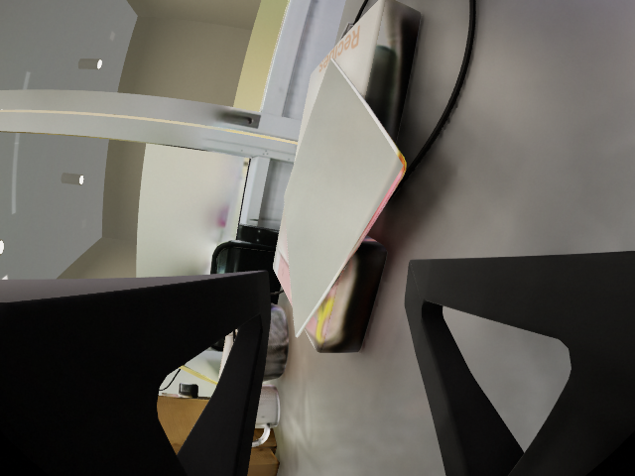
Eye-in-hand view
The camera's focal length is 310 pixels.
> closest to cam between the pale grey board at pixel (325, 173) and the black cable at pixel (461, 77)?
black cable
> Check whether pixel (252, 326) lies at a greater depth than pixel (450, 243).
no
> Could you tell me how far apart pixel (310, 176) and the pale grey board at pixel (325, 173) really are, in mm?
48
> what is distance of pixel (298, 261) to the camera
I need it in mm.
310
